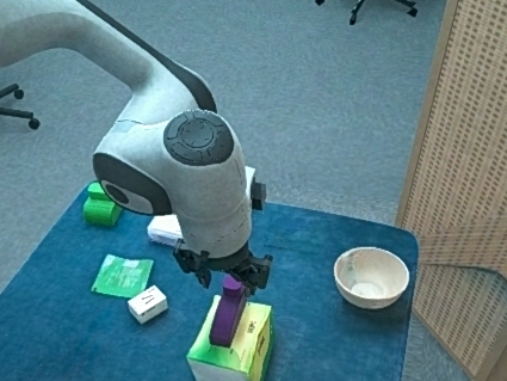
Operator: Find the true width of the beige bowl at (370,268).
a) 11.9 centimeters b) 19.7 centimeters
Robot: a
Operator: Checking: how far is the purple block at (226,320) from my camera right now?
a) 179.2 centimeters b) 84.7 centimeters
Robot: b
